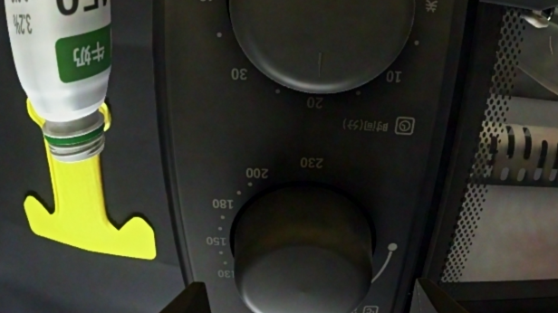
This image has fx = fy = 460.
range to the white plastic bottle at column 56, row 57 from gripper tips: 18.8 centimetres.
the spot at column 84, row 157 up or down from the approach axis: Down.
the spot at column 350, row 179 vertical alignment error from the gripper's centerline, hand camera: 2.3 centimetres up.
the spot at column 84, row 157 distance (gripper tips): 20.3 centimetres.
